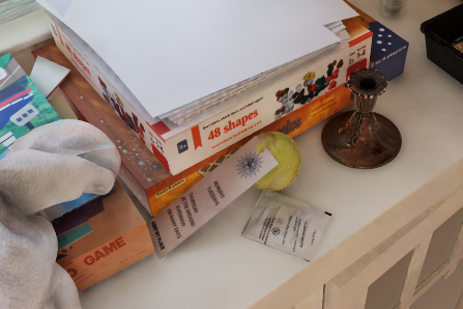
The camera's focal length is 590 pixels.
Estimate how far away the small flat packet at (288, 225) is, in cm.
63.0
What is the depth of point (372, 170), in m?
0.668
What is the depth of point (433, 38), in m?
0.746
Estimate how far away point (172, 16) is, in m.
0.644
